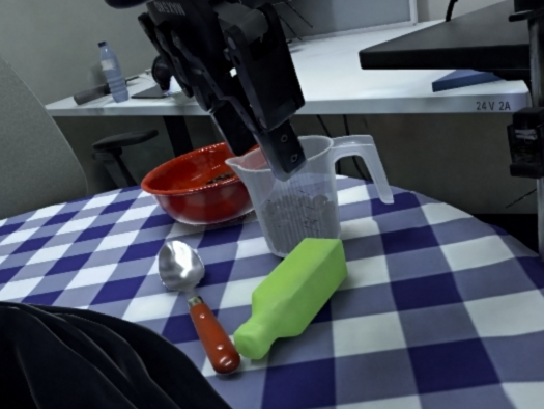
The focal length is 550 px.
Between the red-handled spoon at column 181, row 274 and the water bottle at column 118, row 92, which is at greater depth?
water bottle
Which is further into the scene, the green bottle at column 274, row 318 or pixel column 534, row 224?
pixel column 534, row 224
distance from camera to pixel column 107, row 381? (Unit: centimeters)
19.2
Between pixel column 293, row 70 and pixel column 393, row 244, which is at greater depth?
pixel column 393, row 244
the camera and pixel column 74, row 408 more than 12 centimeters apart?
Yes
